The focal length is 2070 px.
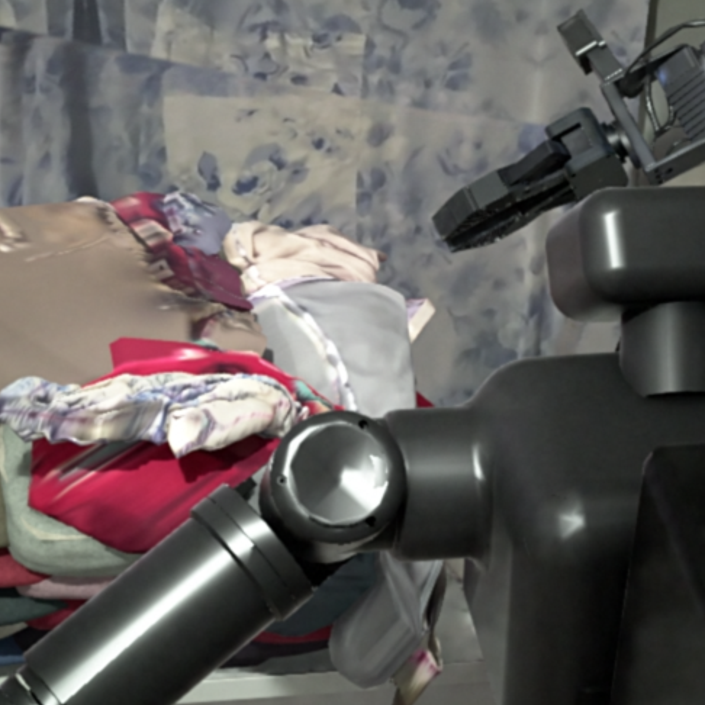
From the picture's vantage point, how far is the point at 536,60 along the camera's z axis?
2.910m

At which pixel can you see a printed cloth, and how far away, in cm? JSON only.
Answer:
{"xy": [198, 401], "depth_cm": 150.0}

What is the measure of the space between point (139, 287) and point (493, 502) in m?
0.476

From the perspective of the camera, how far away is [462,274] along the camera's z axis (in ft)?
10.235

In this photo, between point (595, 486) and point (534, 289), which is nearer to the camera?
point (595, 486)

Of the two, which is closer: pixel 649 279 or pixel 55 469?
pixel 649 279

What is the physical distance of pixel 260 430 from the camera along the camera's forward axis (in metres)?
1.518

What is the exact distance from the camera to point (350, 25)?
2832 mm

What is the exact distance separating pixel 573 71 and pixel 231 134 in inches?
19.52

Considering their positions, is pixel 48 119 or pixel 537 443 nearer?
pixel 537 443

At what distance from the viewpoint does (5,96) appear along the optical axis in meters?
2.852

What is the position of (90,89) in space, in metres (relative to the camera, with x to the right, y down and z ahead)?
(-0.358, -0.361, 2.839)

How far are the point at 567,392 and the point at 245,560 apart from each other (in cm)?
23.1

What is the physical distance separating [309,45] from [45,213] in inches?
44.72

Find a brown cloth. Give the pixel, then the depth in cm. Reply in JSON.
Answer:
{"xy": [64, 285], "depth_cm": 167.9}

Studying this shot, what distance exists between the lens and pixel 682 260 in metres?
1.314

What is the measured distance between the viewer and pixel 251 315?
165.6 centimetres

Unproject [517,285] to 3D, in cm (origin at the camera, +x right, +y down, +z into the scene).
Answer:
(24.9, -10.2, 312.2)

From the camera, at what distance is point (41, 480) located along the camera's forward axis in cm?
156.1
